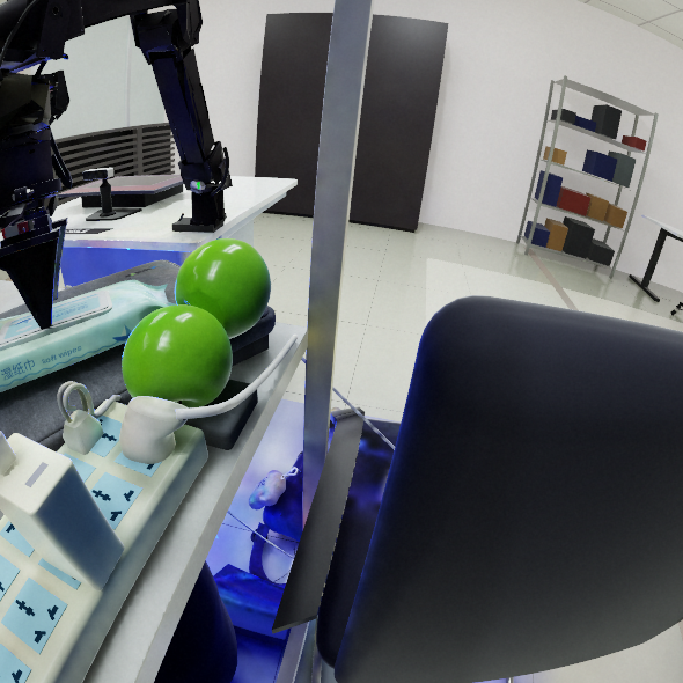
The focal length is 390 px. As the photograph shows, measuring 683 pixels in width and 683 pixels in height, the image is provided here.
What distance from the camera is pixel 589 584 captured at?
0.442 ft

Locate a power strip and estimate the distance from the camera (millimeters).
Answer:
(75,523), 126 millimeters

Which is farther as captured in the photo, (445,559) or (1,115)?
(1,115)

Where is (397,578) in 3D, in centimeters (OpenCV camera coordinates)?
(2.0, 8.8, 12.6)

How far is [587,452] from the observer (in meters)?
0.083

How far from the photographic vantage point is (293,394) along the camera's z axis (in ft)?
4.821

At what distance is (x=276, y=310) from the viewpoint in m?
2.016

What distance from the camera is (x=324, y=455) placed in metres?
0.521

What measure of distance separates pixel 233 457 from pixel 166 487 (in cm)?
6.6

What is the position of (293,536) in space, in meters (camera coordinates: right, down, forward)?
(-0.128, 0.499, 0.918)

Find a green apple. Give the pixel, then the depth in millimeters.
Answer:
(180, 360), 224 millimeters

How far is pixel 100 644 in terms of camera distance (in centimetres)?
13.1

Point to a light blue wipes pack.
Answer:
[89, 320]

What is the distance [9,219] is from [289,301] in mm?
1945

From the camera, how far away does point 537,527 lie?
0.336 feet

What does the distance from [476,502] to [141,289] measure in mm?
348

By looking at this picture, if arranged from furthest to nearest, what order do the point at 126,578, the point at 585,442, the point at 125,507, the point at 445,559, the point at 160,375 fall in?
the point at 160,375, the point at 125,507, the point at 126,578, the point at 445,559, the point at 585,442

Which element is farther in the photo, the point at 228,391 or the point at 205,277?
the point at 228,391

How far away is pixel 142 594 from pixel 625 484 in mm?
233

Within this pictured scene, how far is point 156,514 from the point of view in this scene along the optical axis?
0.192 meters
